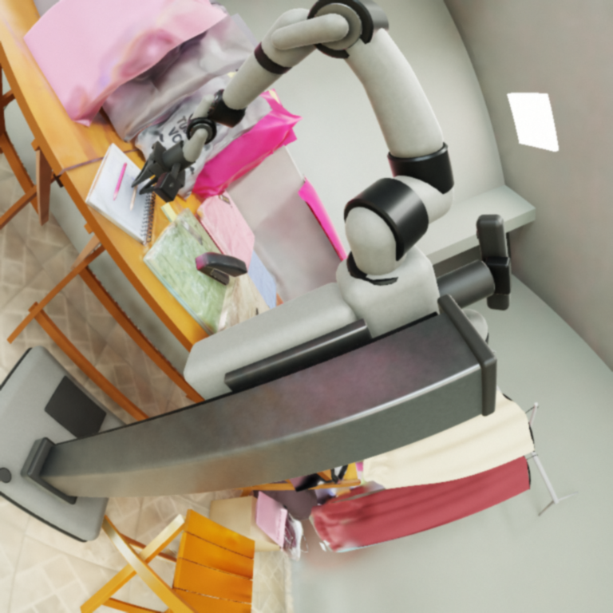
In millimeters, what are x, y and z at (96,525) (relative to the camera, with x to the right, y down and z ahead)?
(-627, 653, 569)

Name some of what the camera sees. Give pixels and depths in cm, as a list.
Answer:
- pink wrapped shirt (214,210): 86.6 cm
- black stapler (222,269): 71.1 cm
- folding chair (221,572): 61.5 cm

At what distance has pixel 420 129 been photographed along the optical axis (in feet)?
1.00

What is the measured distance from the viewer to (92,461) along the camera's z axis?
1.334ft

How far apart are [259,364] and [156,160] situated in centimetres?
42.4

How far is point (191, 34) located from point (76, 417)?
1044 millimetres

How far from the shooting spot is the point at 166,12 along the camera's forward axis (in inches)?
11.81

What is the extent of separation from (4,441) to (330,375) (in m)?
0.86

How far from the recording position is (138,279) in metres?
0.50

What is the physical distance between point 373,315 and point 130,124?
67.9 cm

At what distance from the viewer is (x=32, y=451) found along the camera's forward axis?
0.49 m

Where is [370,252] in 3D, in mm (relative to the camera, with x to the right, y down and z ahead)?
(76, -63, 345)

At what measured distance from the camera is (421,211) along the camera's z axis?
0.33 meters

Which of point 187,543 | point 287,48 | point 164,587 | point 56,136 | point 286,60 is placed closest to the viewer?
point 287,48

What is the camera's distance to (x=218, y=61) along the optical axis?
487 millimetres

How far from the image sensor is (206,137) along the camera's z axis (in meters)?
0.47

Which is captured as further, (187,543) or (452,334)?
(187,543)

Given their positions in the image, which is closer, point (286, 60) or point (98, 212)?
point (286, 60)
